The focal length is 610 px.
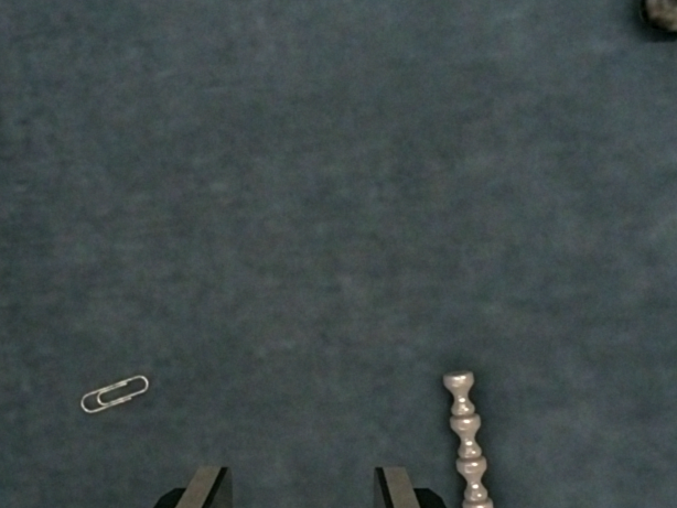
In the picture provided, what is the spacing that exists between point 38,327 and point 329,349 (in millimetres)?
115

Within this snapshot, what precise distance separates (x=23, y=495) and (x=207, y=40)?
0.632ft

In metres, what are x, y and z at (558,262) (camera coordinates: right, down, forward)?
(0.082, 0.004, 0.228)

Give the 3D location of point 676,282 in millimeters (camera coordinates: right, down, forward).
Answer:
(124, 11, 225)

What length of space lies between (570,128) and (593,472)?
12.9 centimetres

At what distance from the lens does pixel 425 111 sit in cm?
23.3

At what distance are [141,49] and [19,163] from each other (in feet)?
0.214

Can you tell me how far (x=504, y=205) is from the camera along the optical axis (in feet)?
0.753

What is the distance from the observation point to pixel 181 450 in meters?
0.230

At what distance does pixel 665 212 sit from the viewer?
0.745ft

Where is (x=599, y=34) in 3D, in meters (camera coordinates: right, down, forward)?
(0.094, -0.078, 0.231)

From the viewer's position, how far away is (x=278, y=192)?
233 mm

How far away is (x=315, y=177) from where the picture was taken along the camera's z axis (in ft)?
0.765

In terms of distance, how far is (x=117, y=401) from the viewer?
232 millimetres

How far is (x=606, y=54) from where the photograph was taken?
23.1 cm

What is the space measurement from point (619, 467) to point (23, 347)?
0.769 ft

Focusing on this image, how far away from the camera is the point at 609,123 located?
0.230 m
